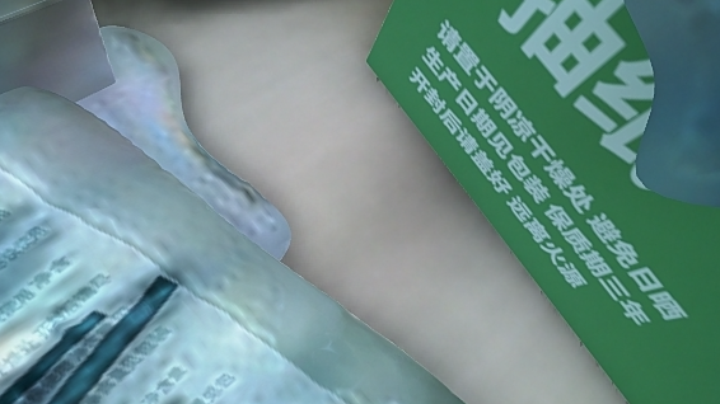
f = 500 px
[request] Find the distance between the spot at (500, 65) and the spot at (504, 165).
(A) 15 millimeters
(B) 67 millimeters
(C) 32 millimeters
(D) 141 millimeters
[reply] (C) 32 millimeters
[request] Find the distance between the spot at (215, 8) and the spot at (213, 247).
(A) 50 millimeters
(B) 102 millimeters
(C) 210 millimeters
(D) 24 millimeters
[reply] (B) 102 millimeters
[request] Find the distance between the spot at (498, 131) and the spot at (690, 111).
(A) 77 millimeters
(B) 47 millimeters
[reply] (A) 77 millimeters
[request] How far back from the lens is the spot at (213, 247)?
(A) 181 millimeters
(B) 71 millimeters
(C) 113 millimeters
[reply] (C) 113 millimeters
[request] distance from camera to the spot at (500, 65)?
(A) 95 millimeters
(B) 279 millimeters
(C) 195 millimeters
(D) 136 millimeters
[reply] (D) 136 millimeters
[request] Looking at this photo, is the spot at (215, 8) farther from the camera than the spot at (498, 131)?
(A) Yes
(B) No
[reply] (A) Yes
